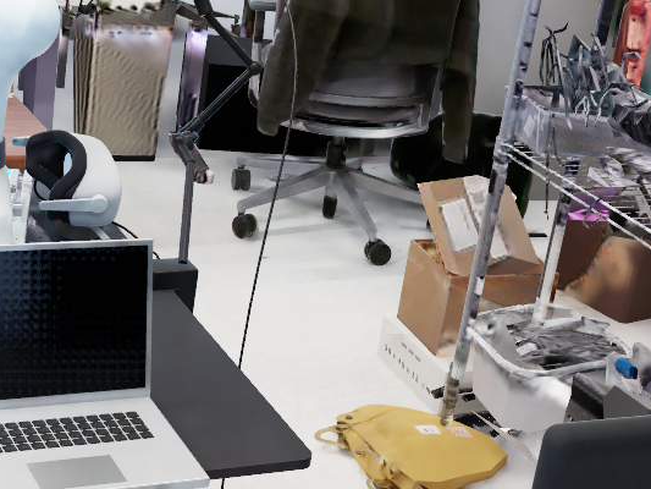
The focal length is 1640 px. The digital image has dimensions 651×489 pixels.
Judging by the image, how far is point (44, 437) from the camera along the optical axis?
6.589 feet

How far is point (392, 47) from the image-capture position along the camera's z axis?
4443 mm

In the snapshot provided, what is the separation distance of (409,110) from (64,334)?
2676 mm

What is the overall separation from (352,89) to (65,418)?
259.0cm

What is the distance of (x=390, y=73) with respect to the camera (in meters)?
4.539

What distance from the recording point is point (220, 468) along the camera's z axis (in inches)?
80.12

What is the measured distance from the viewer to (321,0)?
4.363 m

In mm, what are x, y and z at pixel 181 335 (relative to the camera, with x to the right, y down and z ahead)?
(-207, 131, 2365)

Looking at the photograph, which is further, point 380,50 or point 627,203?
point 380,50

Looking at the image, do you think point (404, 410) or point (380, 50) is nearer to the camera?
point (404, 410)

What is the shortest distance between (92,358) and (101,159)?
556mm

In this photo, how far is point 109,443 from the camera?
2022mm

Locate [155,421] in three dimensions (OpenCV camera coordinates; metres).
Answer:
(-0.216, 0.225, 2.091)

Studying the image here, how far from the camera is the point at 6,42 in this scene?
90.34 inches

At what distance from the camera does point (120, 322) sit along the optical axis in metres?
2.112

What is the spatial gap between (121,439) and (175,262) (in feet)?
1.762

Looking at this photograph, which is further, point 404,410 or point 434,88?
point 434,88
